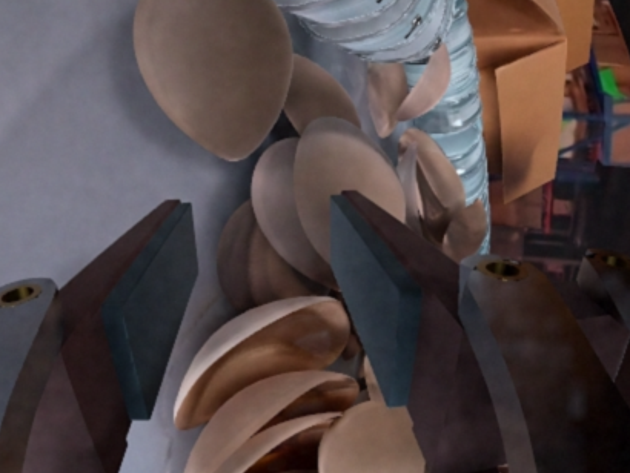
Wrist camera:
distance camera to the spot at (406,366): 56 mm
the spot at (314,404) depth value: 266 mm
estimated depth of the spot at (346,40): 290 mm
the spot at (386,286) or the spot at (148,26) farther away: the spot at (148,26)
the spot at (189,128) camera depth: 178 mm
